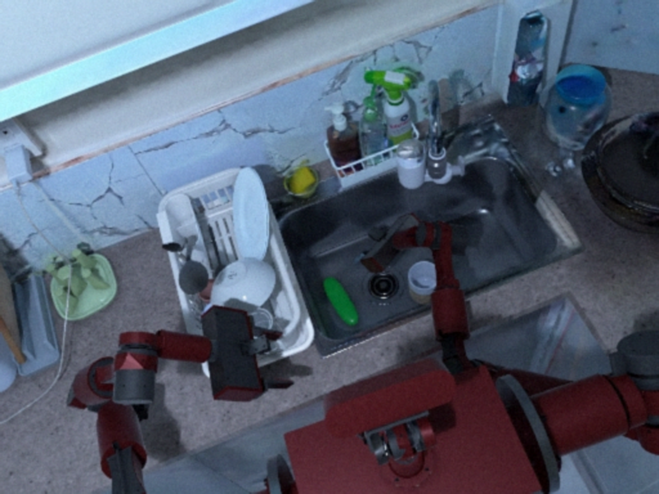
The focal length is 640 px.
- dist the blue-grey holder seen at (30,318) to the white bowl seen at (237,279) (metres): 0.6
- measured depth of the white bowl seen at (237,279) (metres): 1.3
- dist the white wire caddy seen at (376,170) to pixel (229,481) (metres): 1.0
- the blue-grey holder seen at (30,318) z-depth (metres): 1.5
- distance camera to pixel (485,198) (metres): 1.7
